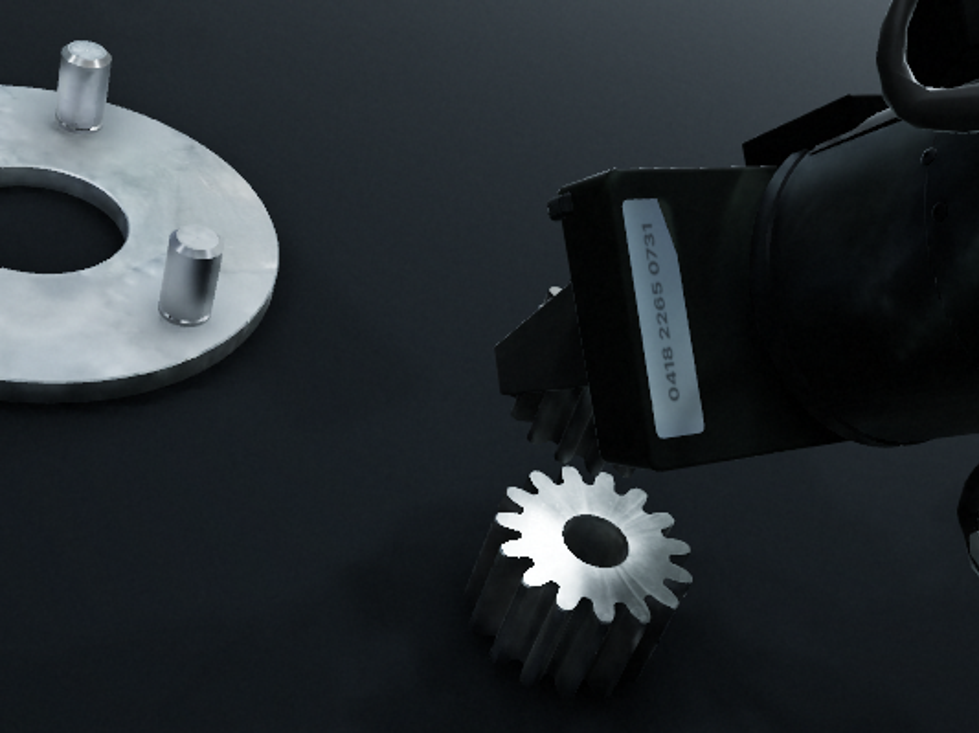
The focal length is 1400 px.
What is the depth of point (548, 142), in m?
0.538
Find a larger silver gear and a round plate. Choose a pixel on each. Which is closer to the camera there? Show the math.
Larger silver gear: pixel (596, 588), depth ~ 32.8 cm
Round plate: pixel (182, 265), depth ~ 37.0 cm
Comparison: 32.8 < 37.0
Answer: larger silver gear
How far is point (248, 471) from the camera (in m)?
0.362
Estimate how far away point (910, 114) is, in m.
0.193
